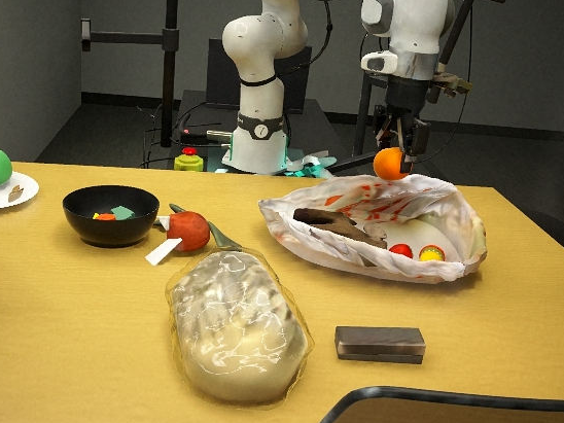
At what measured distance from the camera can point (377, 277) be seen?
1.184m

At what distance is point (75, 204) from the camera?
1266 millimetres

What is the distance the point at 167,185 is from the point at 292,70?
17.97 inches

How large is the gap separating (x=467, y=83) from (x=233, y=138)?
0.721m

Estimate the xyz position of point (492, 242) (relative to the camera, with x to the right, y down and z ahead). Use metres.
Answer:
(0.437, 0.064, 1.417)

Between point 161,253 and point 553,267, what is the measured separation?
755 millimetres

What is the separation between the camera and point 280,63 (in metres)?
2.402

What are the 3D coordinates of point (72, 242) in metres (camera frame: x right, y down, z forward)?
(-0.373, 0.055, 1.217)

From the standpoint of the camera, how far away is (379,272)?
1.178 metres

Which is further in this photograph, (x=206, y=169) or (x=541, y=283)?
(x=206, y=169)

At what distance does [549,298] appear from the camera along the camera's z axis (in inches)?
47.36

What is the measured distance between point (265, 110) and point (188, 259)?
62.2 cm

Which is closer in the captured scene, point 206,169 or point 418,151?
point 418,151

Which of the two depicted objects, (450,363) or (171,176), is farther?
(171,176)

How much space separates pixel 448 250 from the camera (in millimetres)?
1331

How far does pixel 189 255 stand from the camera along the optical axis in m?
1.215

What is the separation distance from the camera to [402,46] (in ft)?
3.835

